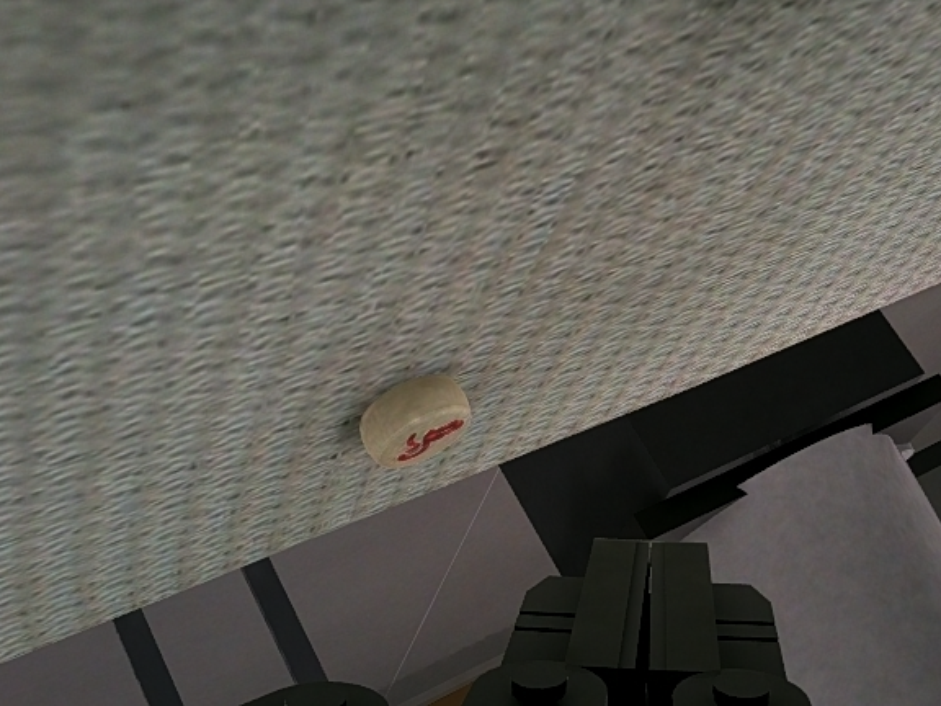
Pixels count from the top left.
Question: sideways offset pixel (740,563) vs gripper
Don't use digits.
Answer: Three centimetres right

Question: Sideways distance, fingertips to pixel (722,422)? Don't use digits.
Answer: Two centimetres right

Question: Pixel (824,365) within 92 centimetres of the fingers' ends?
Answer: Yes

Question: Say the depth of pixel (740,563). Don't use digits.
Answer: Fifty-three centimetres

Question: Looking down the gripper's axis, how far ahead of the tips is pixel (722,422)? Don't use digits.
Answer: Thirty-seven centimetres

